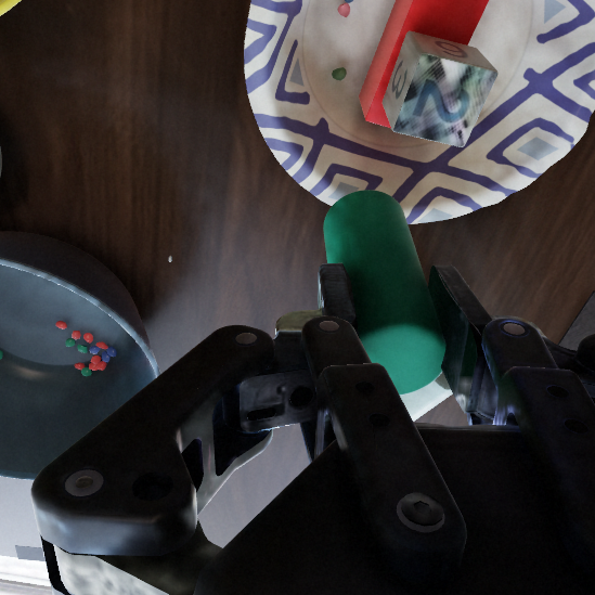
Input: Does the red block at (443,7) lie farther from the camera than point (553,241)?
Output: No.
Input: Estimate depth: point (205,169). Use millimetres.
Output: 296
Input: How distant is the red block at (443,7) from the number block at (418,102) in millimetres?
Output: 41
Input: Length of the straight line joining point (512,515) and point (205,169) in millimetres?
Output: 248
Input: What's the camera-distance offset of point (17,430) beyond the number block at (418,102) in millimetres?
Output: 147
